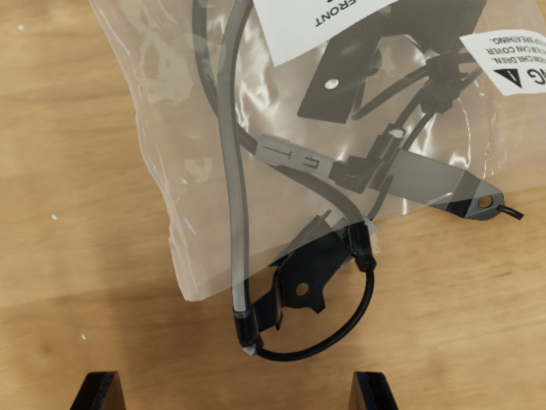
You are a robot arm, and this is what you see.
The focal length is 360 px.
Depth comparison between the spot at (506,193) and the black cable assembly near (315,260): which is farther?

the spot at (506,193)

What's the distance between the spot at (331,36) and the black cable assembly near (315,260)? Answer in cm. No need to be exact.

roughly 10 centimeters

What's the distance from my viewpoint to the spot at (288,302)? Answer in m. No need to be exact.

roughly 0.18 meters

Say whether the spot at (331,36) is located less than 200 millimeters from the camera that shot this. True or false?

true

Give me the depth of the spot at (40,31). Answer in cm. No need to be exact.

roughly 19 centimeters

